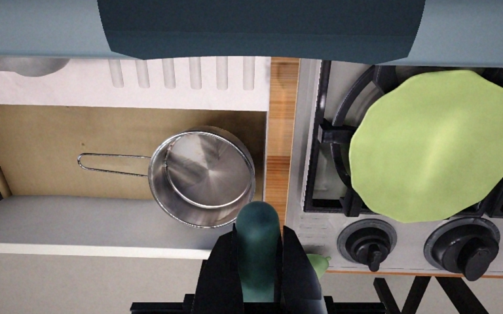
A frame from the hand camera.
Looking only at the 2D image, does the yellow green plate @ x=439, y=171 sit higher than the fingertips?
Yes

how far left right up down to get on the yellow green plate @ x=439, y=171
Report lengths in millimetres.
119 millimeters to the right, 18 millimeters up

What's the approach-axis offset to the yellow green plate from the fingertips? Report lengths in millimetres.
46 millimeters

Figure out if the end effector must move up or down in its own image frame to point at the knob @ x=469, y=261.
Down

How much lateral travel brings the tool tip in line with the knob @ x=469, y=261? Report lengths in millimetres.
165 millimeters to the right

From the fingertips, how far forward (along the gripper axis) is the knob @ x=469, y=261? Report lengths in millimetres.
44 millimeters

